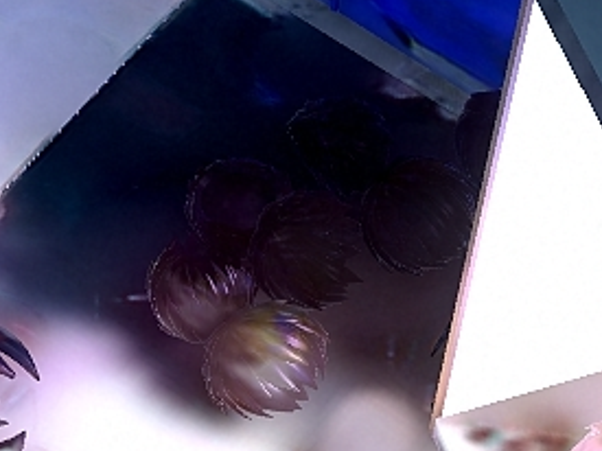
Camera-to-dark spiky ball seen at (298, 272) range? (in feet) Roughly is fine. 5
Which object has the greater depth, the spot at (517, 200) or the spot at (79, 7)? spot at (79, 7)
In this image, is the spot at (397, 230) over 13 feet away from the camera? no
